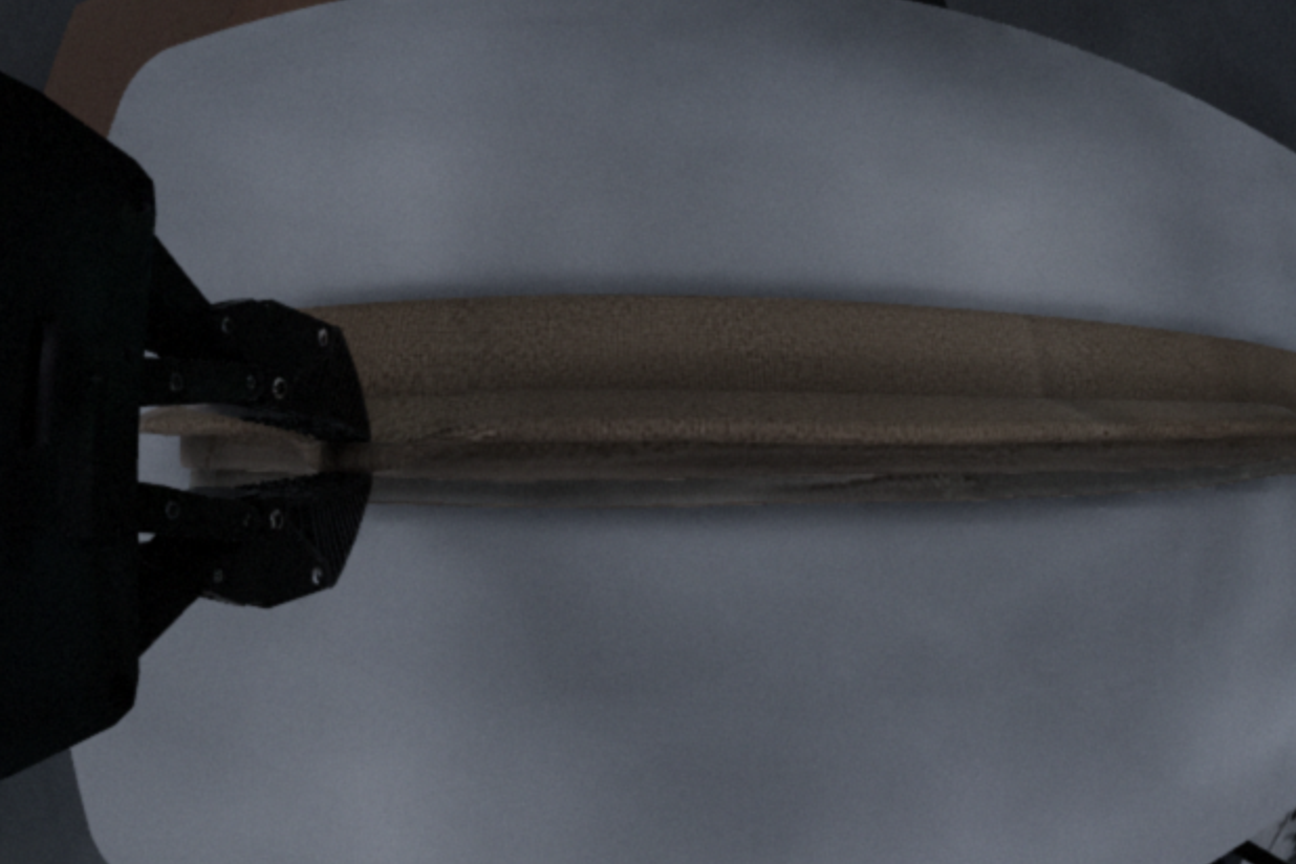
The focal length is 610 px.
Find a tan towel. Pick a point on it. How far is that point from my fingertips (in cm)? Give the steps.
Where the fingertips would meet: at (354, 456), depth ≈ 19.8 cm
Tan towel: at (565, 397), depth ≈ 21.6 cm
Ahead = object depth - fingertip depth = 21.6 - 19.8 = 1.8 cm
Right of the fingertips ≈ 7.2 cm
Down from the fingertips ≈ -2.1 cm
Straight-line distance = √(ahead² + right² + down²) = √(1.8² + 7.2² + (-2.1)²) = 7.7 cm
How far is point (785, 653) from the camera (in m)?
0.241
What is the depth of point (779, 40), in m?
0.271
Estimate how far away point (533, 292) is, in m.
0.265
